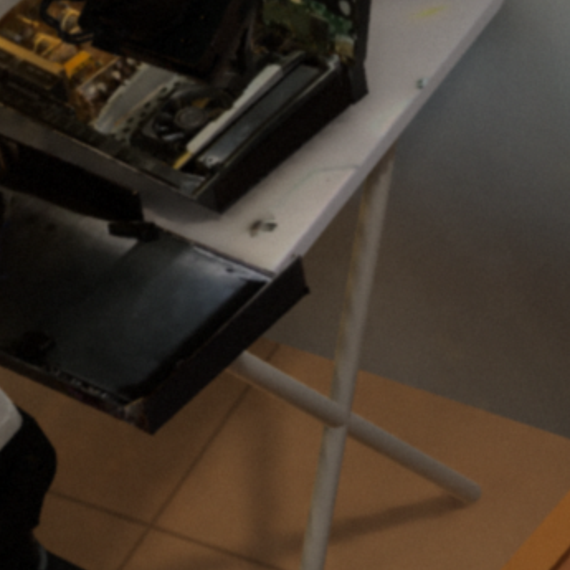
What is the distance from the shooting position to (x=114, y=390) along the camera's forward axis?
2.278m

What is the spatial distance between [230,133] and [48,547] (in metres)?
0.776

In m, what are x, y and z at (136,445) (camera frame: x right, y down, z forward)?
(-0.153, 0.165, 3.127)

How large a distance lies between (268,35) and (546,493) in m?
0.697

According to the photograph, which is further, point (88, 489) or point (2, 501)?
point (88, 489)

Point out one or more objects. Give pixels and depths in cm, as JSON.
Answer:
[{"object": "black open case", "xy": [144, 344], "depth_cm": 231.1}]

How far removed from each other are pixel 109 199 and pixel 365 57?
0.802ft

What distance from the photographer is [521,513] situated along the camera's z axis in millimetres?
2976

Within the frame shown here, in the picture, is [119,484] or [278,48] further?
[119,484]

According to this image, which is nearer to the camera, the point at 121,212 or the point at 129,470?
the point at 121,212

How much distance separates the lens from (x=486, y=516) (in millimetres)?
2981

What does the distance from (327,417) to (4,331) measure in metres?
0.403

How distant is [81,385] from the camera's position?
89.88 inches

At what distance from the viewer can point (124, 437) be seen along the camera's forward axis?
10.294ft

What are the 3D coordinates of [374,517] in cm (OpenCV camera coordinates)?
(8.8, 23.1, 300.4)

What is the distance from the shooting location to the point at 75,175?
95.52 inches

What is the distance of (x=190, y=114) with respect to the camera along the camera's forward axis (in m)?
2.453

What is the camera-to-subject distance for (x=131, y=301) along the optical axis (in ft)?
7.703
